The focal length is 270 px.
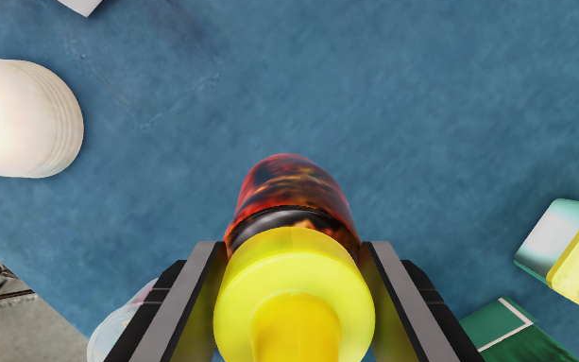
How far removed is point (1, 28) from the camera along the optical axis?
0.867 feet

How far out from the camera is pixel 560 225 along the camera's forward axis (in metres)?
0.260

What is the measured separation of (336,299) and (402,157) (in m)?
0.245

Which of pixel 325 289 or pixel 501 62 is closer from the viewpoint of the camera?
pixel 325 289

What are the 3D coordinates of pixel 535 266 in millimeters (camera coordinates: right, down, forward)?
(245, 85, 263)

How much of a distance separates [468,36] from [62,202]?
44.9 centimetres

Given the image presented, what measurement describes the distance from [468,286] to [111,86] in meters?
0.436

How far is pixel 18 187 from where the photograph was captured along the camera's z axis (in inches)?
11.41

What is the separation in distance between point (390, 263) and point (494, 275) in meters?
0.320

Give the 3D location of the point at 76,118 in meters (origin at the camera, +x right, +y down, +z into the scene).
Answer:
(-0.211, -0.062, 0.269)

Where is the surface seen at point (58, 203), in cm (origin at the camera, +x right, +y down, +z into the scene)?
(-25.0, 2.4, 29.2)

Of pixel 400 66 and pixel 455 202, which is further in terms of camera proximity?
pixel 455 202

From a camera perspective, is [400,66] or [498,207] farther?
[498,207]

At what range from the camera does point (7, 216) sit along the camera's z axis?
0.296 metres

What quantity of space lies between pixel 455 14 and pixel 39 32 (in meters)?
0.402

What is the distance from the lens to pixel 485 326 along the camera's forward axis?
281mm

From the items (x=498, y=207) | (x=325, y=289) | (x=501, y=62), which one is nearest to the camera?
(x=325, y=289)

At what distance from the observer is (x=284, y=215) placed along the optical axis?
8.3 cm

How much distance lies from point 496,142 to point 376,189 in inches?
5.12

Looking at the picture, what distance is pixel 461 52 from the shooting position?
0.259 meters

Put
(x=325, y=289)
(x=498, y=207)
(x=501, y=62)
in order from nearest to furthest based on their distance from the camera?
(x=325, y=289)
(x=501, y=62)
(x=498, y=207)

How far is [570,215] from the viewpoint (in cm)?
25.6

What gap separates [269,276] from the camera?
0.061 m
